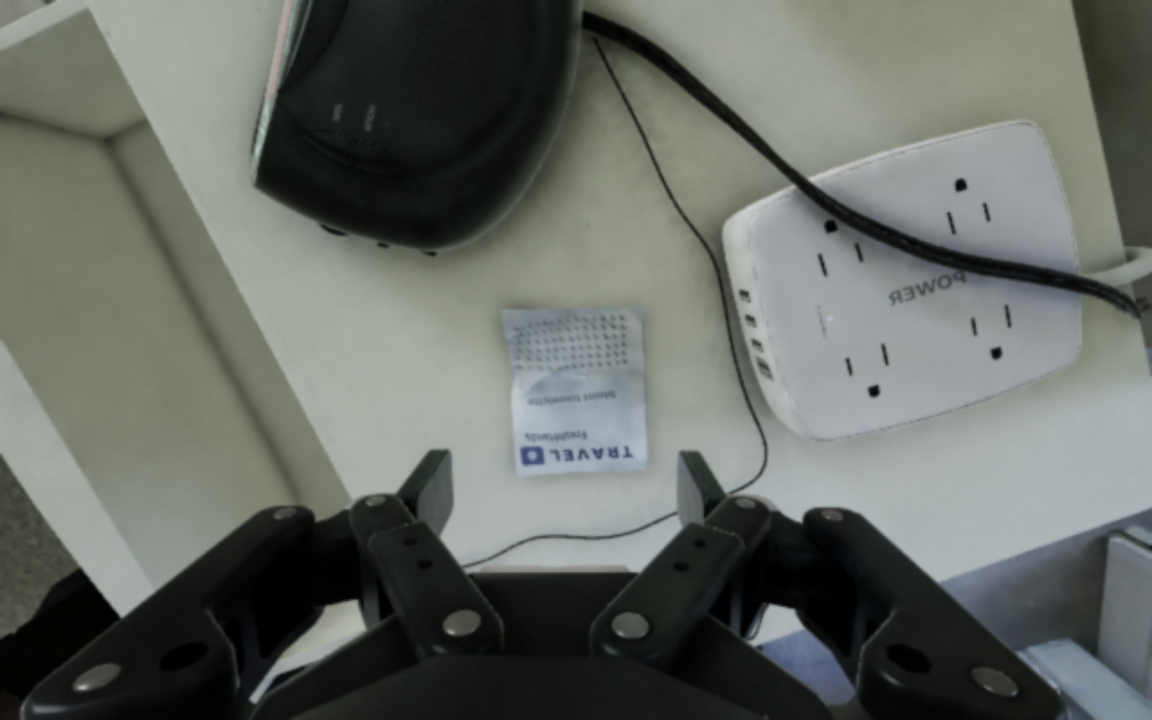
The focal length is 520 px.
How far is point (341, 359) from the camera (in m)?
0.232
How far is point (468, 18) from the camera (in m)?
0.160
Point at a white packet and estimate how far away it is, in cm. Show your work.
Pixel: (558, 371)
Opposite edges: (572, 308), (579, 471)
Size in pixels = sqrt((579 - 572)^2 + (471 - 308)^2) = 163 px
True size: about 7.4 cm
Depth = focal length * true size / size in pixels = 520 * 7.4 / 163 = 23.6 cm
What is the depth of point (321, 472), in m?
0.437
